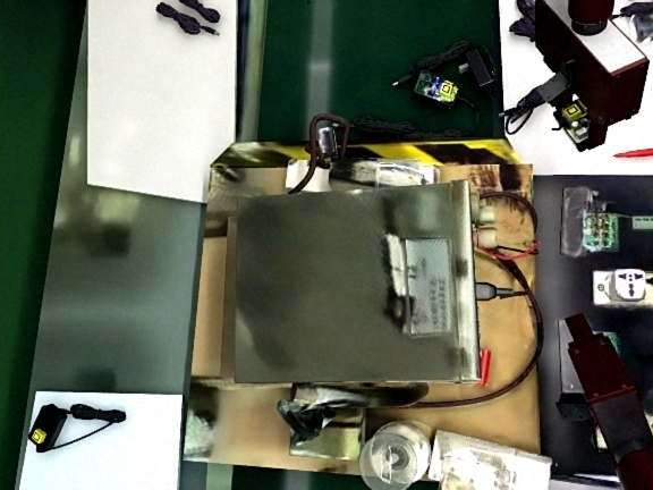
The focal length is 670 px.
(1) Let me know the depth of the white plug adapter at (635, 288).
A: 35 inches
B: 72 inches
C: 8 inches
D: 17 inches
Solution: A
(2) Which of the green circuit board at (595, 238) and the surface at (443, 293) is at the greater distance from the camera?
A: the green circuit board at (595, 238)
B: the surface at (443, 293)
Solution: A
(3) What's the length of the vector from the green circuit board at (595, 238) to the white plug adapter at (635, 288)?
A: 2 inches
B: 4 inches
Solution: B
(4) depth of the surface at (13, 165)
A: 60 inches
B: 86 inches
Solution: B
(5) what is distance of the surface at (498, 453) to the camera
A: 58 inches
B: 35 inches
Solution: B
(6) What distance separates the surface at (498, 453) from the surface at (617, 136)?
A: 48 inches
B: 20 inches
C: 31 inches
Solution: B
